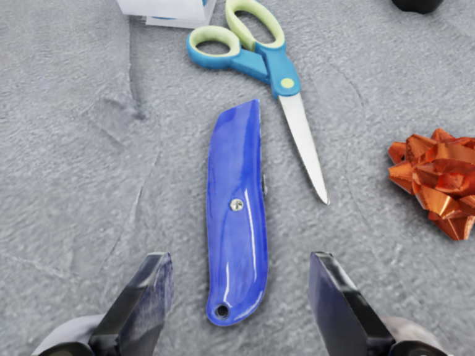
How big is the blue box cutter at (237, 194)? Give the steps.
Physical span ≈ 13.2 cm
Edges: (237, 105), (237, 322)
Span in the image = 322 − 105 = 217 px
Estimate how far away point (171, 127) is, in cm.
17.2
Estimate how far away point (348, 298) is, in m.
0.06
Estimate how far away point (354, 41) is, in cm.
21.3
